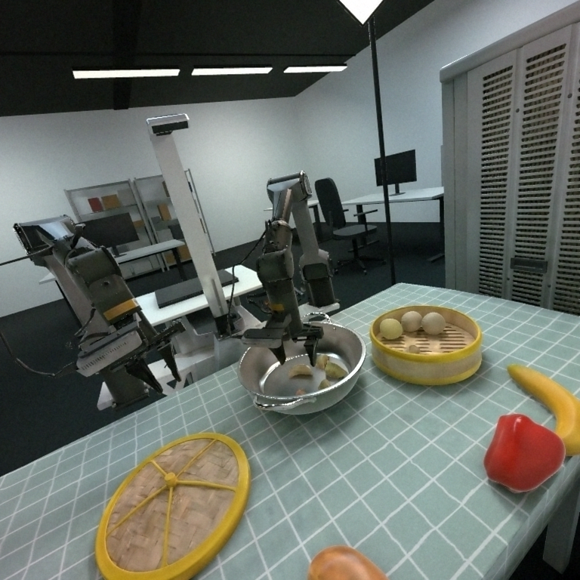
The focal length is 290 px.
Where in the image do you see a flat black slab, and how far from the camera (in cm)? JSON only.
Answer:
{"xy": [189, 293], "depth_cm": 112.0}

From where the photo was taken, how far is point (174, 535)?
37.4 centimetres

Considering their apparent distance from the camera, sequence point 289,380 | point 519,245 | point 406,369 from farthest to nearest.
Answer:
point 519,245 > point 289,380 > point 406,369

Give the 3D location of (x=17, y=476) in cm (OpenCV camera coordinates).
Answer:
(-52.3, 35.9, 55.6)

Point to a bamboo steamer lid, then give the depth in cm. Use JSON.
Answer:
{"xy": [204, 512], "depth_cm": 39.6}

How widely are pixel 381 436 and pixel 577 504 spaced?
65.0 cm

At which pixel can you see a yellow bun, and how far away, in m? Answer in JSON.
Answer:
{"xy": [387, 326], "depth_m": 0.670}

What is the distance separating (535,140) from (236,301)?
1131 millimetres

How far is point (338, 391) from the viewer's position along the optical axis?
522 millimetres

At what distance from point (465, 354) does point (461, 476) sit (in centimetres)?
21.6

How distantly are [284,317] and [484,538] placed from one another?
41.4cm

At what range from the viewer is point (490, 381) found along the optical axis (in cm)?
53.6

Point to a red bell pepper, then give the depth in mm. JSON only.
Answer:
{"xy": [505, 458], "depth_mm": 355}

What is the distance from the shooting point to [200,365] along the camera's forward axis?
3.058 ft

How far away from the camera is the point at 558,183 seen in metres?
0.751

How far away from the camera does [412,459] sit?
16.90 inches

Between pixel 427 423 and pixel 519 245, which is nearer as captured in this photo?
pixel 427 423

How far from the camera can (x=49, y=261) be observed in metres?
0.618

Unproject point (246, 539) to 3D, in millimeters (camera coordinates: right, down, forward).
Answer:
(-56, 324, 375)

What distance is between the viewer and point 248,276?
1.251 metres

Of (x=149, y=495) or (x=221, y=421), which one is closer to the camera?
(x=149, y=495)
